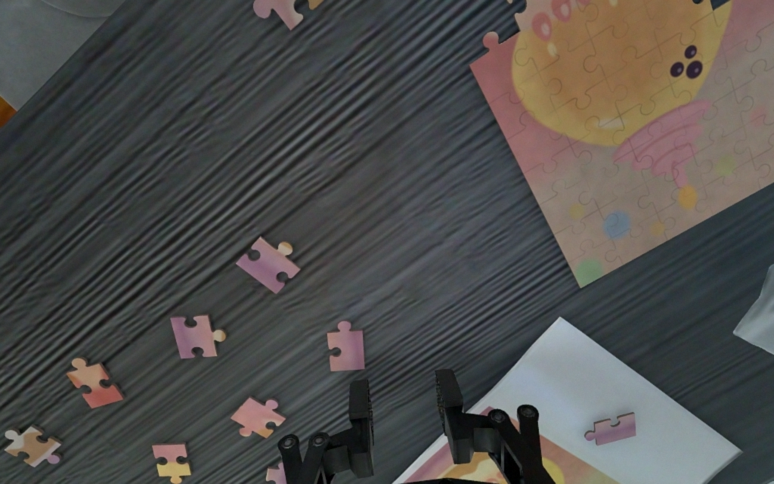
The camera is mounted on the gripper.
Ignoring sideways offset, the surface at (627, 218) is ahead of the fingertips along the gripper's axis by 20 millimetres.
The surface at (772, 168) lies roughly 178 millimetres from the fingertips.
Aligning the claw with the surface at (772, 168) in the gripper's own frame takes 152 millimetres right and 90 millimetres up.
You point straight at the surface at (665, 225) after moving 113 millimetres right and 66 millimetres up.
